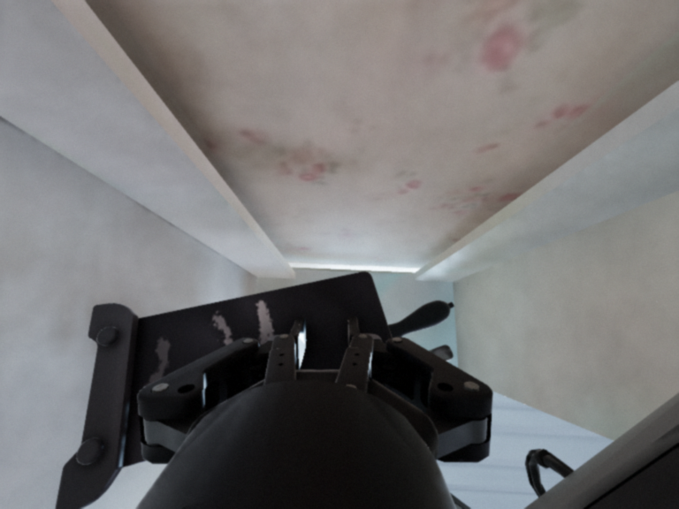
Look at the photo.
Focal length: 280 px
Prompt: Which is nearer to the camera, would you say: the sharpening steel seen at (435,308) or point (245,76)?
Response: point (245,76)

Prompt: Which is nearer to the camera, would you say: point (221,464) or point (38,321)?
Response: point (221,464)

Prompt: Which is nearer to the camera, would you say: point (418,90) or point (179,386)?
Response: point (179,386)

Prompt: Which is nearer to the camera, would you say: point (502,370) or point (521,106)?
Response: point (521,106)

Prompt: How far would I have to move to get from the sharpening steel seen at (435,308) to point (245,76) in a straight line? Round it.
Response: 28 cm

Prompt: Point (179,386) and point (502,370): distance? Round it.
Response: 53 cm

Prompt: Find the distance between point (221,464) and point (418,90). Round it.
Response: 23 cm

